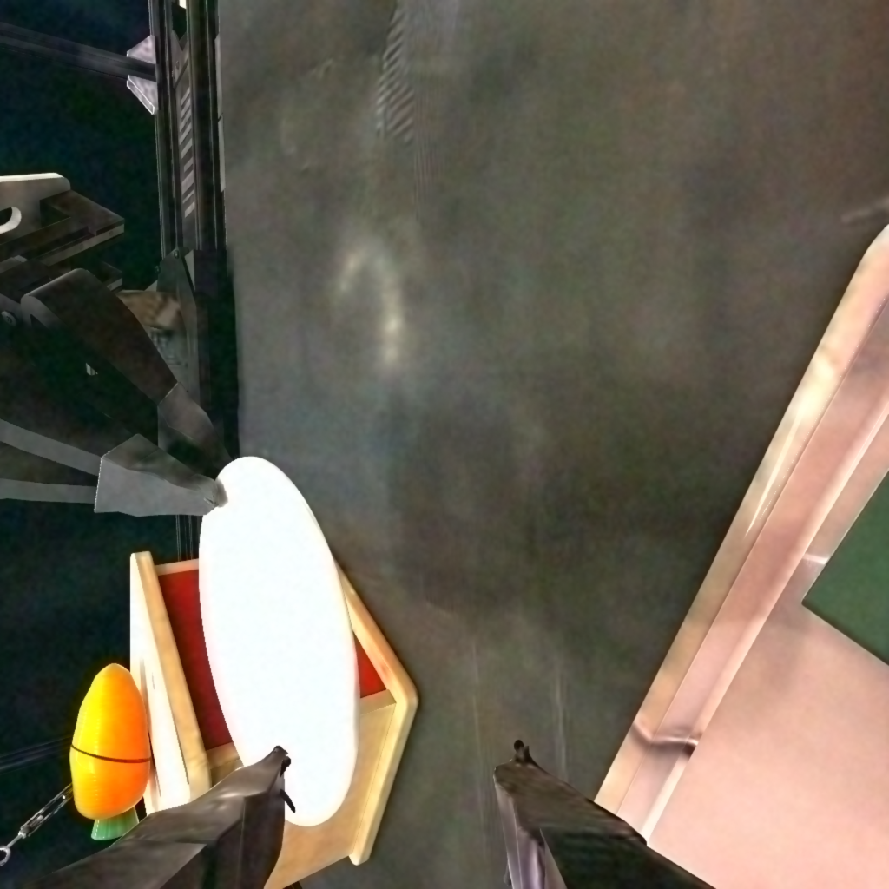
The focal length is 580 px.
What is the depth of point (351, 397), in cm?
33.3
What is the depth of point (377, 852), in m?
0.343
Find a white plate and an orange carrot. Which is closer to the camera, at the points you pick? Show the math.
White plate: pixel (269, 529), depth: about 16.9 cm
Orange carrot: pixel (107, 782), depth: about 28.3 cm
Depths: 16.9 < 28.3
Closer to the camera: white plate
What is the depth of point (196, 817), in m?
0.081
